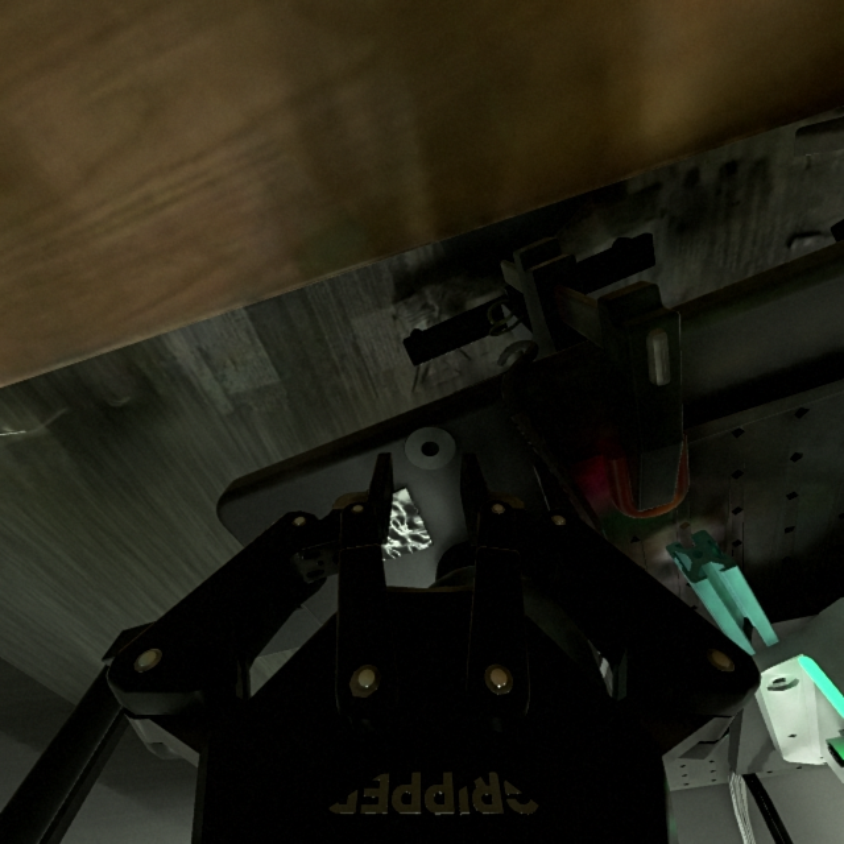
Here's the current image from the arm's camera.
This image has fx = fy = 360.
Is pixel (441,42) left or right of the gripper, and by how much? Reply in plain English.
Answer: Something like 7 mm right.
L/R offset to pixel (524,102) from the tips? Reply in plain English.
Answer: Approximately 48 mm right.
Could you work out how far sideways the hand must move to line up with pixel (71,249)? Reply in plain English.
Answer: 204 mm left, roughly.
Would the hand remain short of pixel (71,249) following a 70 mm forward move along its axis? Answer yes or no.
Answer: Yes.
Does pointing the jaws straight at pixel (441,42) require an upward or a downward shift in the gripper camera image? Reply in plain English.
Answer: The gripper should go up.
